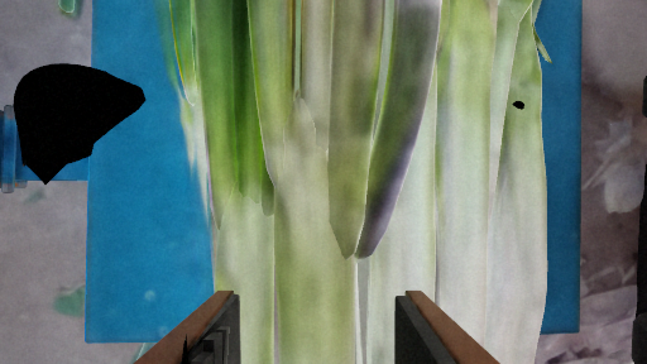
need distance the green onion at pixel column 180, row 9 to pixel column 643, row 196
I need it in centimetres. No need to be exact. 51
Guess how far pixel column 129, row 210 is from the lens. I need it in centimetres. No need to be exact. 23
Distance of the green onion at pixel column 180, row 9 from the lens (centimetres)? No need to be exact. 18
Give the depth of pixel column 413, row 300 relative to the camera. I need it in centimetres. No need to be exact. 7
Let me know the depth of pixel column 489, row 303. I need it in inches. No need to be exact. 7
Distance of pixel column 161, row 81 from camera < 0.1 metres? Nope
